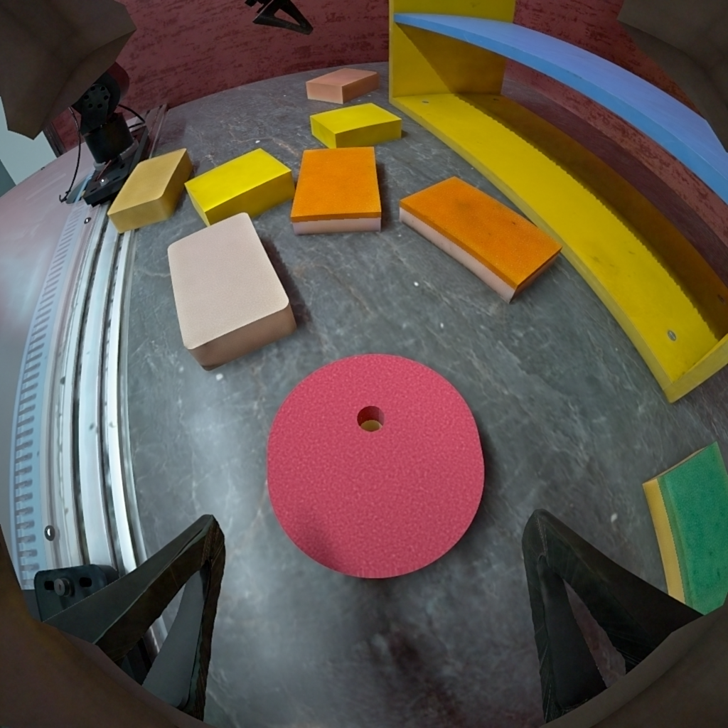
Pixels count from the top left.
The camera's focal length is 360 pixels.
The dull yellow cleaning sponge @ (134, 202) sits 365 mm from the gripper's fingertips.
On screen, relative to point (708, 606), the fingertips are higher.
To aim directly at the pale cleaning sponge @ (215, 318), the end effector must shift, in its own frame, up.
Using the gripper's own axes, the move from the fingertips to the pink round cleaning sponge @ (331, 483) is 18 mm to the left, 23 mm down and 45 mm forward.
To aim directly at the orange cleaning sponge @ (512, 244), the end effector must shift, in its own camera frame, up.
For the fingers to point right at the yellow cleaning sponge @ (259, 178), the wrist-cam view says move up.
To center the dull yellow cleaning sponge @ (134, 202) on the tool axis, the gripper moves 238 mm to the left and 109 mm up.
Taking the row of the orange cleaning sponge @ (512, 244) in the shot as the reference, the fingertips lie below it.
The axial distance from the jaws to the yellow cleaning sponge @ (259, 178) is 252 mm.
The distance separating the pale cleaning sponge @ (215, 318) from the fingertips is 162 mm.
